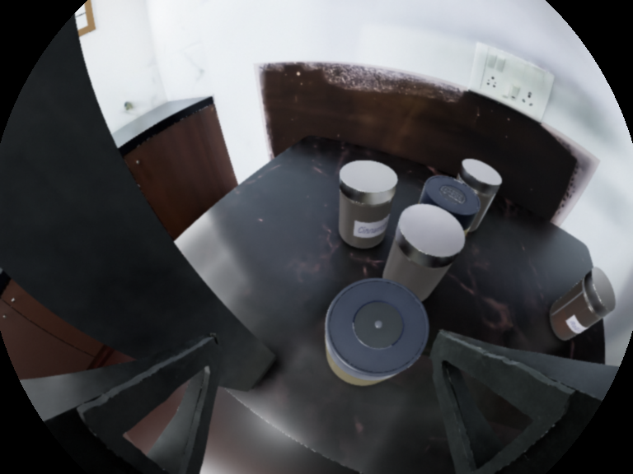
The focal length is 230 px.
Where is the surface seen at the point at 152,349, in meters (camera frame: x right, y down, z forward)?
(-0.081, 0.055, 0.082)

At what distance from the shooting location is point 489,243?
1.115ft

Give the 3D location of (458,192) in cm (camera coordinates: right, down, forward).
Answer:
(20.3, -6.3, 27.7)

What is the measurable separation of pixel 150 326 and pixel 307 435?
8.56 inches

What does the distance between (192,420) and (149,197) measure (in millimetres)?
1153

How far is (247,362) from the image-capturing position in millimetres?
179

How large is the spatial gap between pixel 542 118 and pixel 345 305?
684mm

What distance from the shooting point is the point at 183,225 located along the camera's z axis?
112.7cm

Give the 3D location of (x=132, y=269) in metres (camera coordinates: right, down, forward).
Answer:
(-0.069, 0.012, 0.065)

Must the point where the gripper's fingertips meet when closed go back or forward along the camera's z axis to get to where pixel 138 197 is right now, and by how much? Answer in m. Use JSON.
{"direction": "back", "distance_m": 0.021}

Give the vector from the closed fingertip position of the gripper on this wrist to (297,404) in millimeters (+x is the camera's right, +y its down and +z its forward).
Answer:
(-26, 146, 129)

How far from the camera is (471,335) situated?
9.49 inches

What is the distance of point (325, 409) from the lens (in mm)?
204

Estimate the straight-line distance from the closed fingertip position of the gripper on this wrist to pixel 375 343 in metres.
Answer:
0.098

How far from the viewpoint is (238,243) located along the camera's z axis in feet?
1.228

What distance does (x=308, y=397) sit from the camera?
0.704 ft

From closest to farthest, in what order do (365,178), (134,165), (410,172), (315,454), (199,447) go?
(199,447)
(365,178)
(410,172)
(315,454)
(134,165)

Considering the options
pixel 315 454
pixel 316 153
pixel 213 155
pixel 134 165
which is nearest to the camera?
pixel 316 153

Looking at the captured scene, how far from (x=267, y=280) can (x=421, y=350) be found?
0.768 ft

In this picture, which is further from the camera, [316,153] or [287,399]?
[316,153]

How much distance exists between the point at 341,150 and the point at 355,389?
53.6 centimetres

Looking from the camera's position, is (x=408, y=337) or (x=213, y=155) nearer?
(x=408, y=337)

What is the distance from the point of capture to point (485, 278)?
0.966 ft

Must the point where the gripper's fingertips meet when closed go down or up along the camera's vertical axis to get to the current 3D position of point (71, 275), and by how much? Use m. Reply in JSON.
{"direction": "up", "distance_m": 0.033}

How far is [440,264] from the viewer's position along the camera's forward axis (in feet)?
0.678

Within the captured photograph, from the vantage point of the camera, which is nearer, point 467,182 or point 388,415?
point 388,415

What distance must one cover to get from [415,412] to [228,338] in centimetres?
22.5
